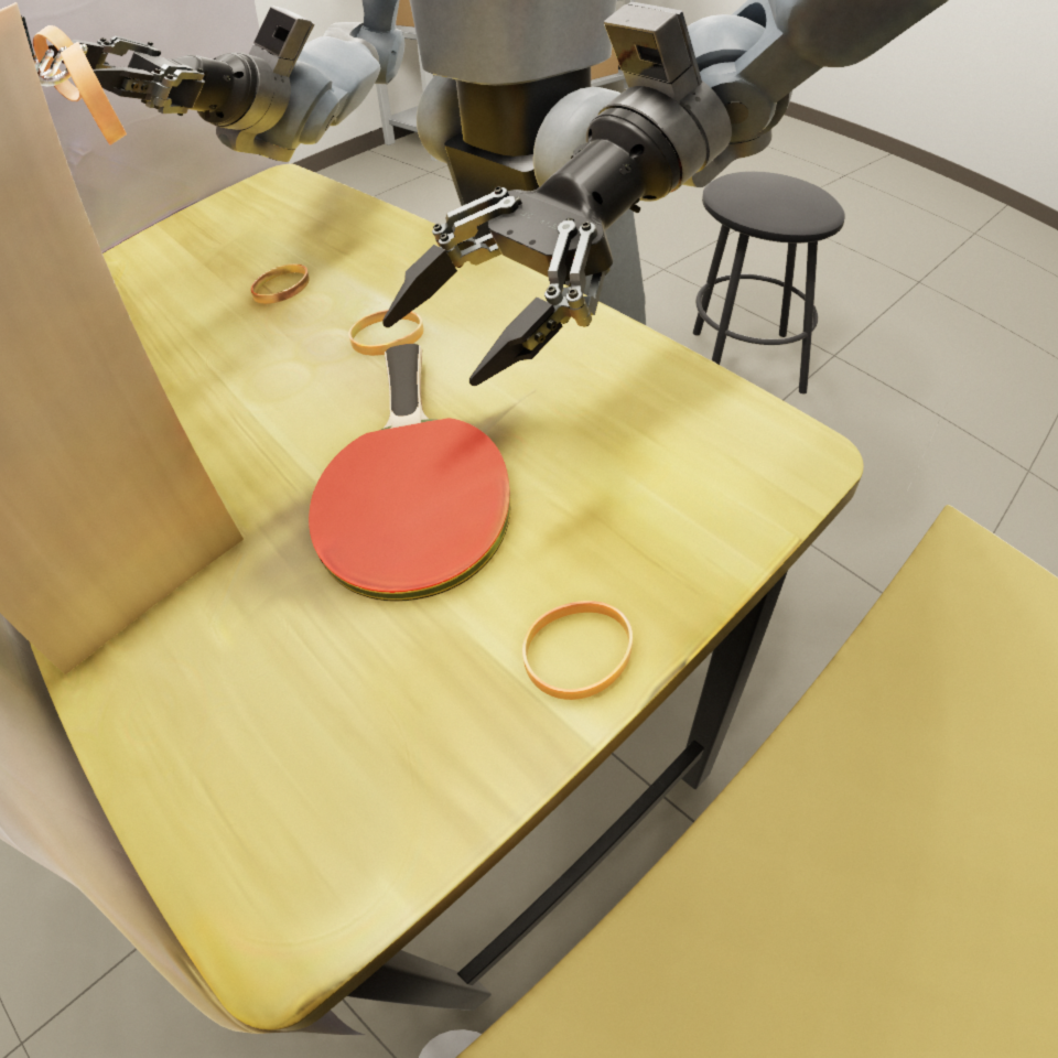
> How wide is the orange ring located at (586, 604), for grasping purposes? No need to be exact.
7 cm, roughly.
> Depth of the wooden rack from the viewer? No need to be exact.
Estimated at 31 cm.
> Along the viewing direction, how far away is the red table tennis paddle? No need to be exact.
The depth is 51 cm.
